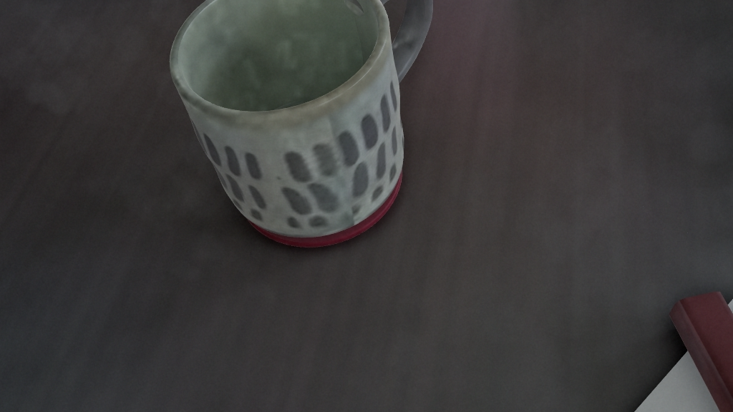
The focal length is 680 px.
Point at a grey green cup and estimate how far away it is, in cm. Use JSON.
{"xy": [331, 94], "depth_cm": 26.7}
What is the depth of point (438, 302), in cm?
31.5
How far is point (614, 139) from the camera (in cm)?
35.7
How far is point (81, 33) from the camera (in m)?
0.471
